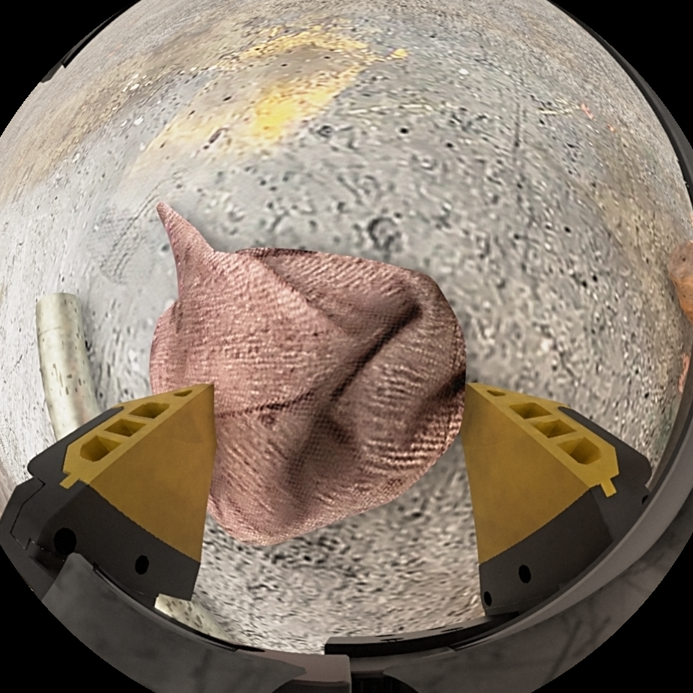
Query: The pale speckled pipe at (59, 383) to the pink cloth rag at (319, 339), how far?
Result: 144 mm
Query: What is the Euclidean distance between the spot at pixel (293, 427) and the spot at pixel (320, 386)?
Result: 16 mm
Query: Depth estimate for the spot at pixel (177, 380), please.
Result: 101 mm
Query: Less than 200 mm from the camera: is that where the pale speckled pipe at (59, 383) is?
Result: yes
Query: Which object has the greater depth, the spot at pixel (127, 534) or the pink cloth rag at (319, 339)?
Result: the pink cloth rag at (319, 339)
